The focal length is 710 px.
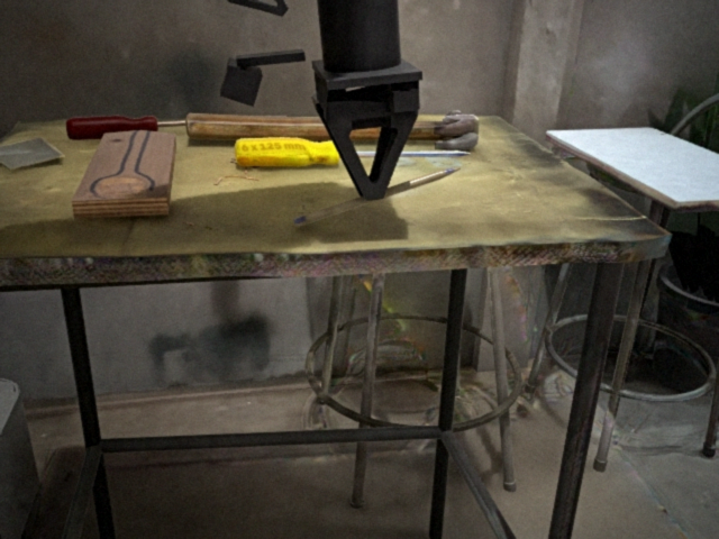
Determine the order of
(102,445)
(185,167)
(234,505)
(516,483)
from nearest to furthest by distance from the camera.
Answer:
(185,167) → (102,445) → (234,505) → (516,483)

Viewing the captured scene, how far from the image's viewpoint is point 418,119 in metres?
0.904

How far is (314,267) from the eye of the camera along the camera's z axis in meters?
0.529

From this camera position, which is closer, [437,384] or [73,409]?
[73,409]

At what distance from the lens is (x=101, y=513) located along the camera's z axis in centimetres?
106.0

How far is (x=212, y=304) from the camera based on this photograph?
58.61 inches

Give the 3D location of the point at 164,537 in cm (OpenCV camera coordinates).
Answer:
(-32.2, 44.3, 116.6)

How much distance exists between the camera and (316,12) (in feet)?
4.235

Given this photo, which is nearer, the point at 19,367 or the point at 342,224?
the point at 342,224

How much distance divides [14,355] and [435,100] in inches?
39.33

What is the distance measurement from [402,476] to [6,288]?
0.974 meters

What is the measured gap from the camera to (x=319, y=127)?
2.524 feet

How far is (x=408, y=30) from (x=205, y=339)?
2.498ft

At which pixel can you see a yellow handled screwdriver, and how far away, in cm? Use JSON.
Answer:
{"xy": [270, 156], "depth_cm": 68.5}

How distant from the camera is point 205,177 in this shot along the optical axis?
2.188ft

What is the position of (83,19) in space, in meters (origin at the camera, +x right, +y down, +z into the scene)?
(-0.473, -0.429, 1.209)

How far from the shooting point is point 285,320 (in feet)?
5.062

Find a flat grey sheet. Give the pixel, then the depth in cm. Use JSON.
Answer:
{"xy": [16, 158], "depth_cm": 67.5}

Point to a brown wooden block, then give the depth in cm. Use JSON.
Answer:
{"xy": [130, 184], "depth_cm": 59.4}

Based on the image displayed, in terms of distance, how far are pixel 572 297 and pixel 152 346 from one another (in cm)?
97.6
